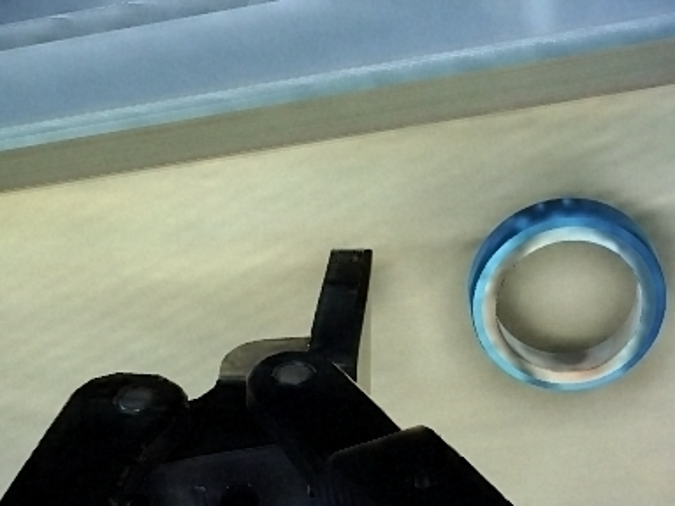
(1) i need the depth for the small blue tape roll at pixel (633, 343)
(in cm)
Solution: 17.9
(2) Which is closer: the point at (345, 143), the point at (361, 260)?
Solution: point at (361, 260)
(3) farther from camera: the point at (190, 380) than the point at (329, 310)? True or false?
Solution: True
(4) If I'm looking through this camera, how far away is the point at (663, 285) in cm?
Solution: 17.4
